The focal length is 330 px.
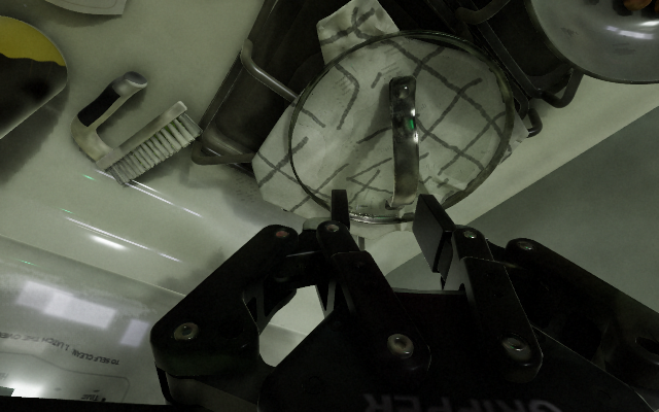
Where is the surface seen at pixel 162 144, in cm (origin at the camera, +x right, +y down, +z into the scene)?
(-13.6, -5.0, 26.7)

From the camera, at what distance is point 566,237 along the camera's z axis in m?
0.319

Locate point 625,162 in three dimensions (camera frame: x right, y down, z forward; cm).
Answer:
(27.7, -4.1, 30.8)

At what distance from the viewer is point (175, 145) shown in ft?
0.857

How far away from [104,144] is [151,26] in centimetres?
11.7

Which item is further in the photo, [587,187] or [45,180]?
[587,187]

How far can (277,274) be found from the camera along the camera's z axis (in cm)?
11.6

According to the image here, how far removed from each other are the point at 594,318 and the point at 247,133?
11.45 inches

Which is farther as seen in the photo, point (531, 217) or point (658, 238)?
point (531, 217)

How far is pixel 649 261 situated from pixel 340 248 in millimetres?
297

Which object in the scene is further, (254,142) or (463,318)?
(254,142)

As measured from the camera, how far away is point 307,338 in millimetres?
80

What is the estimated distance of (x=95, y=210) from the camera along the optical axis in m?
0.279

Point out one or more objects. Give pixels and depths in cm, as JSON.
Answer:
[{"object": "grate", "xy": [199, 142], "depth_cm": 29.2}, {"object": "scrub brush", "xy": [165, 137], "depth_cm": 26.4}, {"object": "glass lid", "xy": [454, 119], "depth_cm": 22.7}, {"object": "white checked towel", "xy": [290, 197], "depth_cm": 28.8}]

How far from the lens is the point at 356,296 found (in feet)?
0.271

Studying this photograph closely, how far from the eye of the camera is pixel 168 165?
0.318 m

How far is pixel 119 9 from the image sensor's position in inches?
8.90
